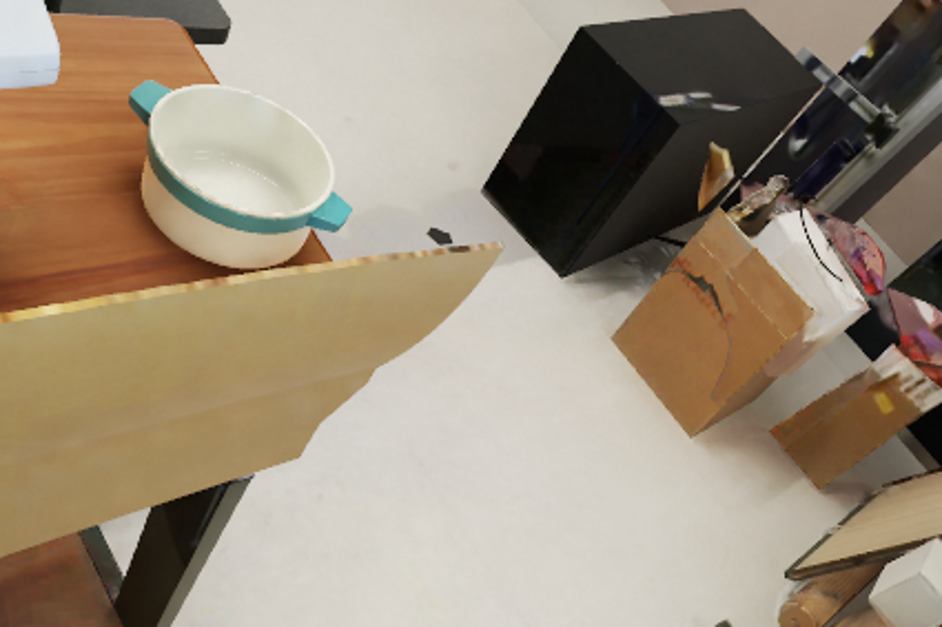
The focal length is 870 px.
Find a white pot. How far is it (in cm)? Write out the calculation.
Position in the image: (244, 193)
Edges: (141, 183), (330, 156)
Span in pixels = √((330 − 141)² + (183 − 156)²) = 191 px
Real span ≈ 13.0 cm
Depth = focal length × real span / span in pixels = 870 × 13.0 / 191 = 59.2 cm
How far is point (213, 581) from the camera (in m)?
1.28
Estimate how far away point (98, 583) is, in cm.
112.4
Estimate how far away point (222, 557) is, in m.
1.30
